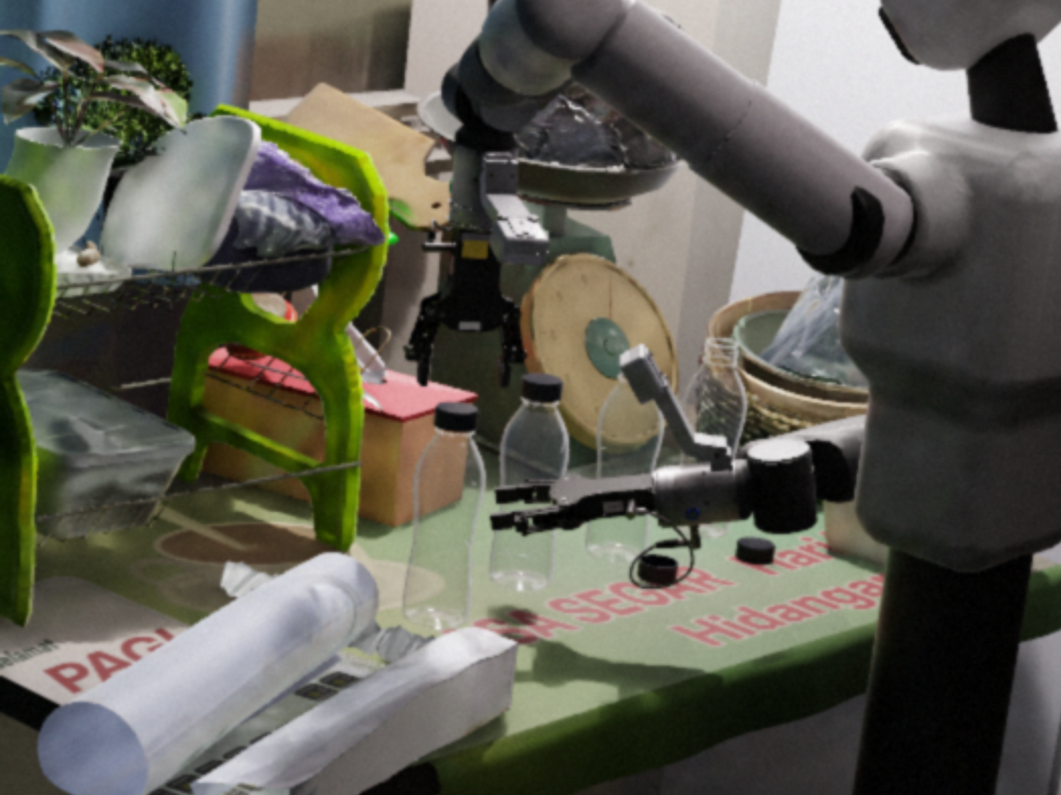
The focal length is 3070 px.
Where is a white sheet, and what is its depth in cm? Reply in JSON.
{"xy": [154, 733], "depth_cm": 238.2}
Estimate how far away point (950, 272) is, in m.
2.58
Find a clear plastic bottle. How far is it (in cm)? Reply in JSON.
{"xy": [436, 571], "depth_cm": 284.6}
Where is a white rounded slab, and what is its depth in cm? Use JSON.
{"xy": [181, 179], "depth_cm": 287.0}
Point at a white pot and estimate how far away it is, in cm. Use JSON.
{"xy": [65, 183], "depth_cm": 276.2}
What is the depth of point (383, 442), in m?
3.12
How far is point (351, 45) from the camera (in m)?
3.56
